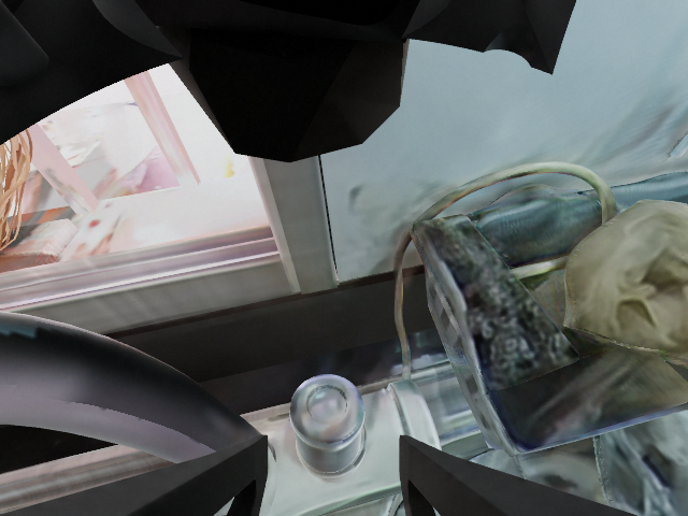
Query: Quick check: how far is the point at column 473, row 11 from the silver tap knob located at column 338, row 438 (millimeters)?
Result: approximately 151 millimeters
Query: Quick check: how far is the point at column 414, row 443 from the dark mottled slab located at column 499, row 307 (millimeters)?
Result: approximately 110 millimeters
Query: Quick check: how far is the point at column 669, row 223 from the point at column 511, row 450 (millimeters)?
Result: approximately 143 millimeters
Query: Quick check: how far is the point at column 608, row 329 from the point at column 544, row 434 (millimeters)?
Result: approximately 68 millimeters
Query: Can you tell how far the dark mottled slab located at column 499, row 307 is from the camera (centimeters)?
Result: approximately 17.6 centimeters
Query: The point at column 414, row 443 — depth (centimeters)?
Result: approximately 9.2 centimeters
